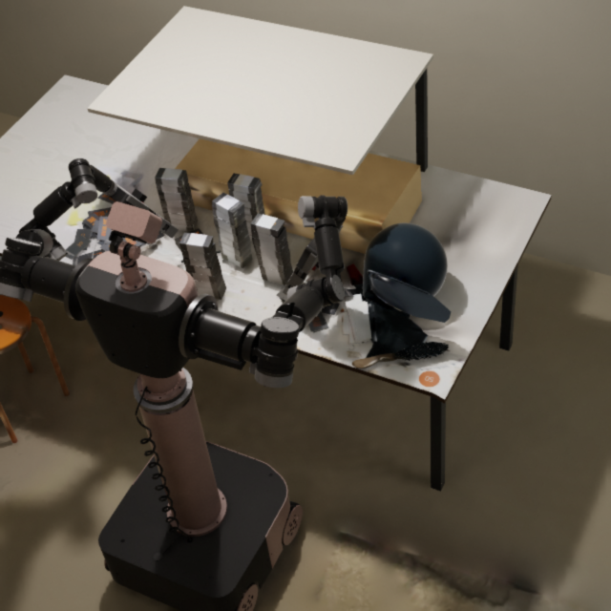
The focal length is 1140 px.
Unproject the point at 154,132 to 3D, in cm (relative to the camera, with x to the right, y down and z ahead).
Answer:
(-55.0, -63.0, 414.6)

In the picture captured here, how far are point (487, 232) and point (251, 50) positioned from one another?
95.3 cm

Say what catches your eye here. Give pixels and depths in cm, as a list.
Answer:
- orange stool (12, 331): 392.2 cm
- white papers (359, 321): 341.5 cm
- dark blue headgear (398, 248): 330.3 cm

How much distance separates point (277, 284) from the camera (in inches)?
140.24

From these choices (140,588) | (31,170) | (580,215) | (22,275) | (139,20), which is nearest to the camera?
(22,275)

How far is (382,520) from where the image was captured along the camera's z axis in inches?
150.15

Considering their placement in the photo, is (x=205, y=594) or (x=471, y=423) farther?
(x=471, y=423)

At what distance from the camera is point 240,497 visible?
3.629 metres

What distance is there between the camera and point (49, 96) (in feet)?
14.273

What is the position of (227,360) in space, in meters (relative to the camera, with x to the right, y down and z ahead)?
(-0.194, 0.137, 2.839)

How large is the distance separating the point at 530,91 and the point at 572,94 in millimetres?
153

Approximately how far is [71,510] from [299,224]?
50.35 inches

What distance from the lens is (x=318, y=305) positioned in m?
2.895

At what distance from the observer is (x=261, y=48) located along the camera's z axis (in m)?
3.655

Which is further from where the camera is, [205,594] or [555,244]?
[555,244]

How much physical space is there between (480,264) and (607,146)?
864mm

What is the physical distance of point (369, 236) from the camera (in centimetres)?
355.6

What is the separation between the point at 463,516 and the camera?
3.798m
